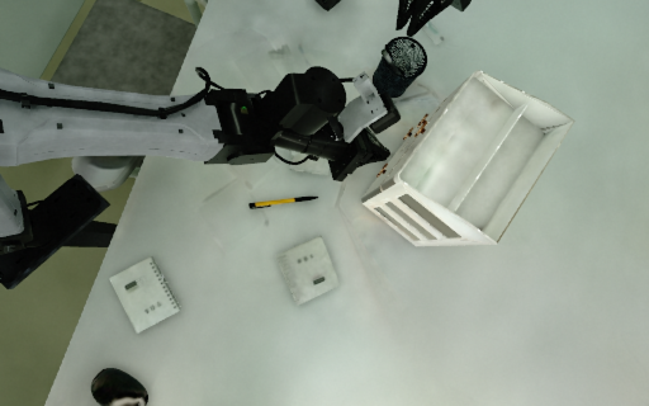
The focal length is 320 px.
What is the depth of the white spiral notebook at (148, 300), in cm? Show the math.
True size ≈ 11.1 cm
Endpoints: (130, 266), (159, 320)
Apparent size = √((159 - 130)² + (320 - 266)²) = 61 px
Depth = focal length × true size / apparent size = 320 × 11.1 / 61 = 58.2 cm
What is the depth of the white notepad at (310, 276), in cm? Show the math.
True size ≈ 10.3 cm
Endpoints: (297, 246), (319, 295)
Apparent size = √((319 - 297)² + (295 - 246)²) = 54 px
Depth = focal length × true size / apparent size = 320 × 10.3 / 54 = 61.0 cm
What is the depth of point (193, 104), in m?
0.32
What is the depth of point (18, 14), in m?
0.78
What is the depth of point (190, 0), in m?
0.77
